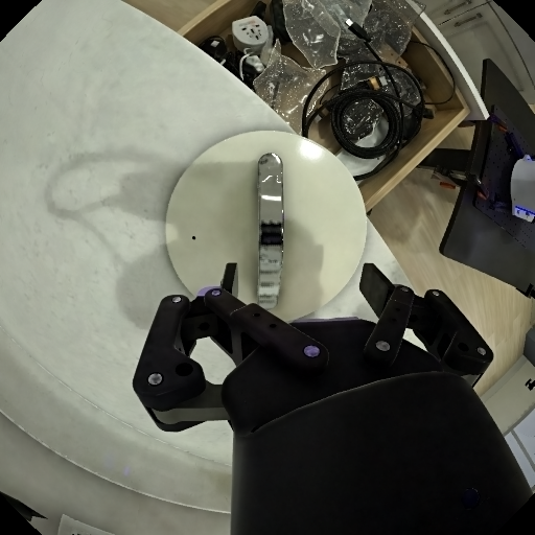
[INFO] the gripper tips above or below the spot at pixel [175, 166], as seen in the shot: Below
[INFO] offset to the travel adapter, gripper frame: 4.1 cm left, 29.3 cm up and 23.3 cm forward
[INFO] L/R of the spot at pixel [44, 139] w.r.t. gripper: Left
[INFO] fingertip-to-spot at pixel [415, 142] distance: 38.0 cm
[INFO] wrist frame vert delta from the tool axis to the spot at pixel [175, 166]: 7.1 cm up
